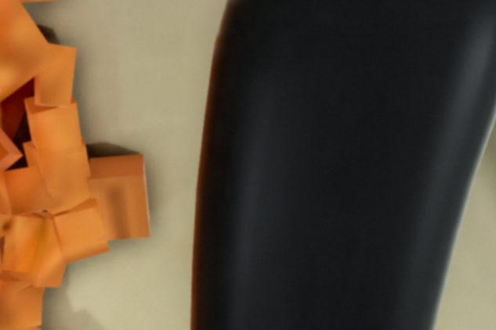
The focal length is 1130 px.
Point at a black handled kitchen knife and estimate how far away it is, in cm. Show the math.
Pixel: (356, 101)
Opposite edges: (195, 212), (448, 277)
Apparent size = sqrt((448 - 195)^2 + (277 - 212)^2) = 261 px
Physical size ≈ 1.6 cm
Distance from the camera = focal length * physical size / apparent size = 1130 * 1.6 / 261 = 6.9 cm
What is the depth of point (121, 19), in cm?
13.1
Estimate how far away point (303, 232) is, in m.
0.07
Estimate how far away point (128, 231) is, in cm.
13.6
